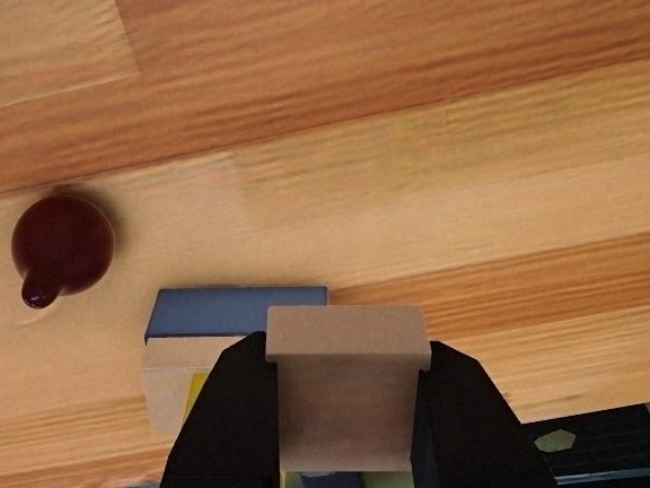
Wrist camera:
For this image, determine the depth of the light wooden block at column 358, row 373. 0.140 m.
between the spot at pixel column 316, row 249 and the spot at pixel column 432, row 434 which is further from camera The spot at pixel column 316, row 249.
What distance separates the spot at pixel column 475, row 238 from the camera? 0.268 m.
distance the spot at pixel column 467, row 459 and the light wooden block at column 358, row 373 0.027 m.
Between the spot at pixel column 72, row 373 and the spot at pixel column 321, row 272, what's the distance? 0.105 m.
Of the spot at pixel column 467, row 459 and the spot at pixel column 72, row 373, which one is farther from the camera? The spot at pixel column 72, row 373.
